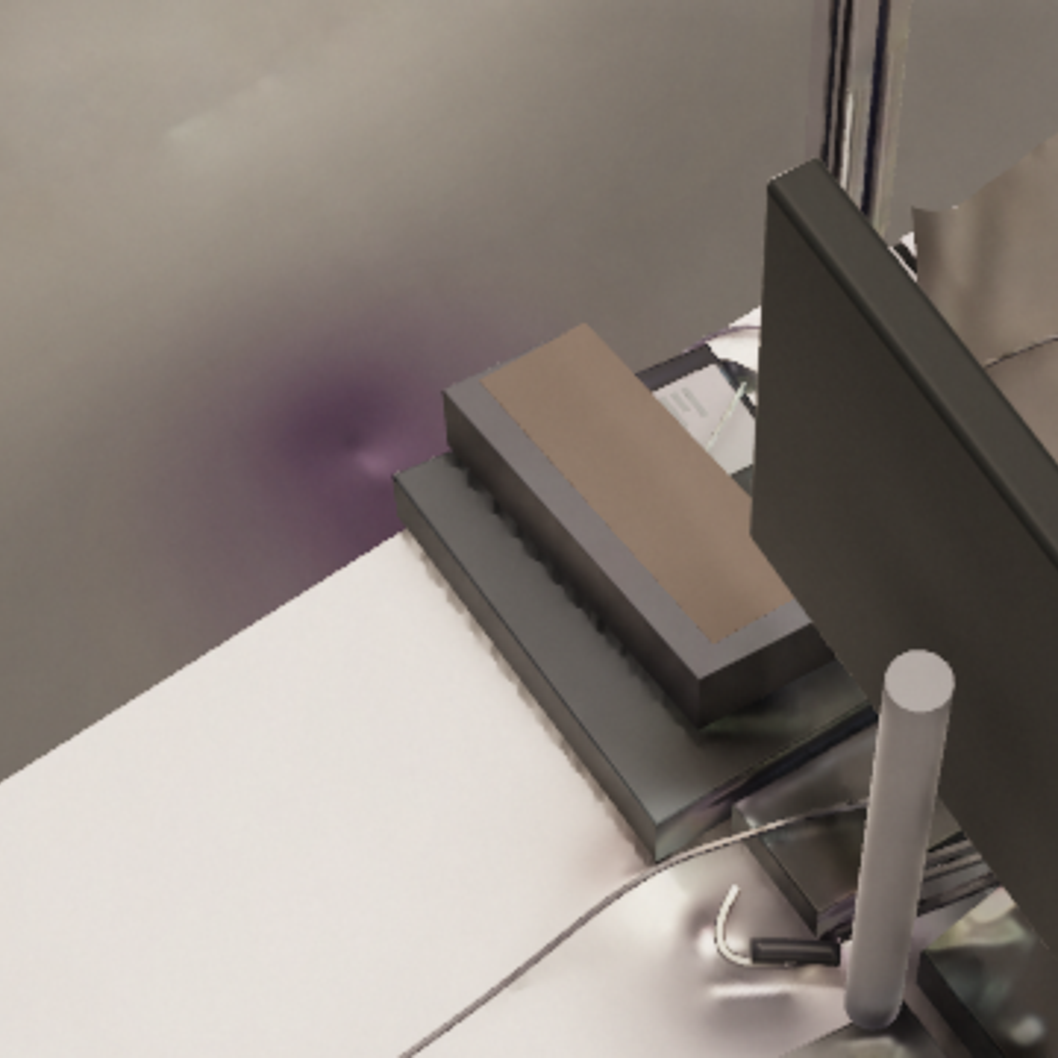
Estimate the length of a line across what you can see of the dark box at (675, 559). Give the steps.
Real size ≈ 25.4 cm
Edge pixels: (502, 361), (785, 684)
Size in pixels = √((785 - 502)² + (684 - 361)²) = 429 px
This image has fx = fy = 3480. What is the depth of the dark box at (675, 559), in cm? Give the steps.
Distance = focal length · real size / size in pixels = 3480 · 25.4 / 429 = 206.0 cm
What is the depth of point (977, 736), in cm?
168.4
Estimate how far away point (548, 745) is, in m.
2.06
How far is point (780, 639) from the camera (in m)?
1.96
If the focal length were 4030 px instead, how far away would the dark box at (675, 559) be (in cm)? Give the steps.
Distance = focal length · real size / size in pixels = 4030 · 25.4 / 429 = 238.6 cm
